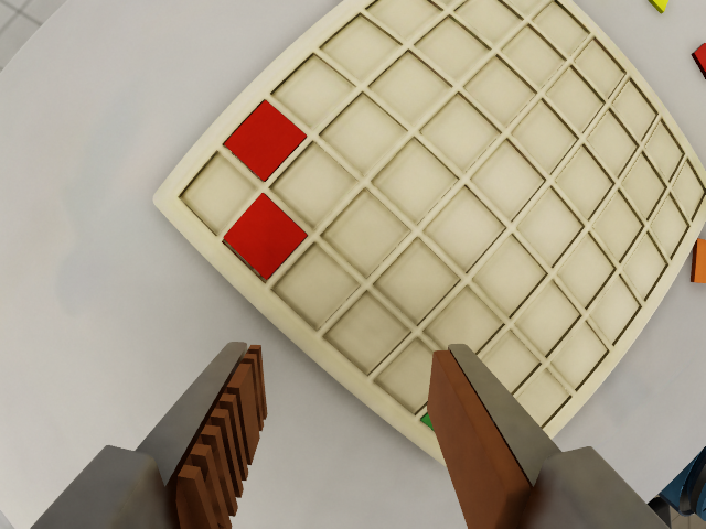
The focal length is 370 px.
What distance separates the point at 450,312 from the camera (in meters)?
0.15

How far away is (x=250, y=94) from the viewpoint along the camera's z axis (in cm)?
13.9

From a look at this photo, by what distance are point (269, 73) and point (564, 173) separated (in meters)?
0.14

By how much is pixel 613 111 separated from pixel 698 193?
79 mm

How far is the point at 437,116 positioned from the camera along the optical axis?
141mm

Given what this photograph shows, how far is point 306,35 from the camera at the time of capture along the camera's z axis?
0.448 ft

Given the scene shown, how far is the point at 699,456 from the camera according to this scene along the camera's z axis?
256mm

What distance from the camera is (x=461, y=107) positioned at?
14.1 cm

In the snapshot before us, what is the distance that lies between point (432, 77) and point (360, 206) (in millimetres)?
65

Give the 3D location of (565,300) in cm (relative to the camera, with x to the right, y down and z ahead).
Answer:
(9.6, 1.6, 14.6)

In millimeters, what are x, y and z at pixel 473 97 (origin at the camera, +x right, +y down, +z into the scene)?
(51, -70, 138)

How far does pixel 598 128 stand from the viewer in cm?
14.0

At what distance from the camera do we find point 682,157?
0.456ft

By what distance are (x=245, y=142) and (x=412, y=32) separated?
0.287 feet
